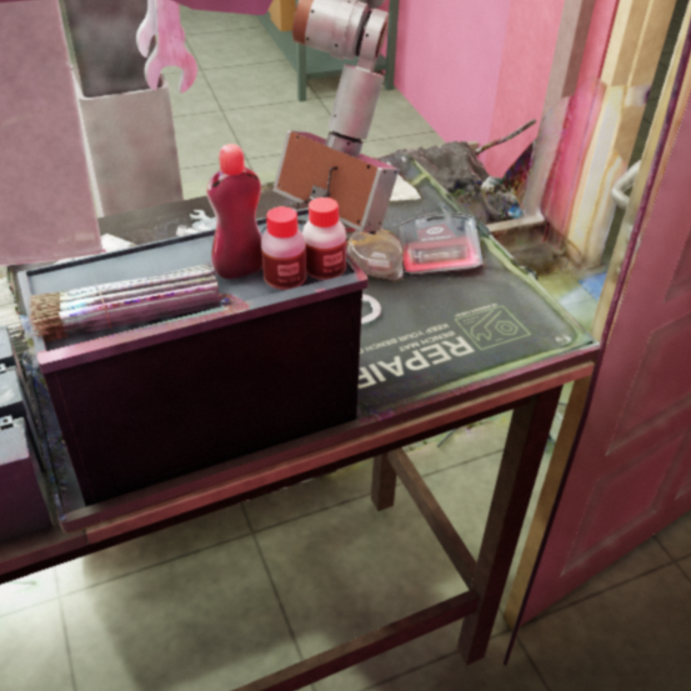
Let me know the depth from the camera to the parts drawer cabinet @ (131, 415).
around 74.0 cm
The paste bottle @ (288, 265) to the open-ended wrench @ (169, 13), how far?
around 22.8 cm
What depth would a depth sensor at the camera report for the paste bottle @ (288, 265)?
around 71.5 cm
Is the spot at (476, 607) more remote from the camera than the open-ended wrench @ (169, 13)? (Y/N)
Y
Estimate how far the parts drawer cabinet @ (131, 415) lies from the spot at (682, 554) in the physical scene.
around 137.0 cm
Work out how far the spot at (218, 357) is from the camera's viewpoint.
around 74.0 cm
